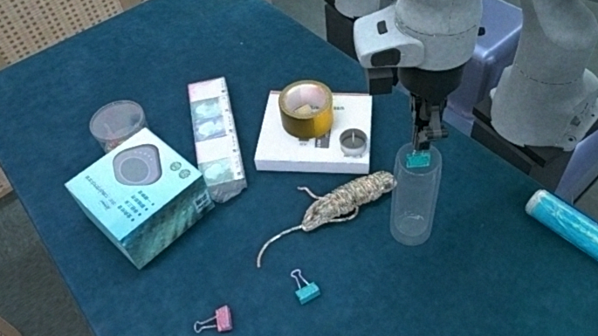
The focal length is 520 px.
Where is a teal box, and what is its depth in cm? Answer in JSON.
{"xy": [140, 173], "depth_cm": 86.6}
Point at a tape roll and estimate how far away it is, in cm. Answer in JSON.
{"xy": [309, 125], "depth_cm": 94.1}
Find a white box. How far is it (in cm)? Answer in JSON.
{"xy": [270, 152], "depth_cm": 95.5}
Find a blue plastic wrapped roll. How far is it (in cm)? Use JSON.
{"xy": [565, 224], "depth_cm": 80.3}
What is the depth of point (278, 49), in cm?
119.7
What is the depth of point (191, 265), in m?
0.851
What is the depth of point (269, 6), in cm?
131.1
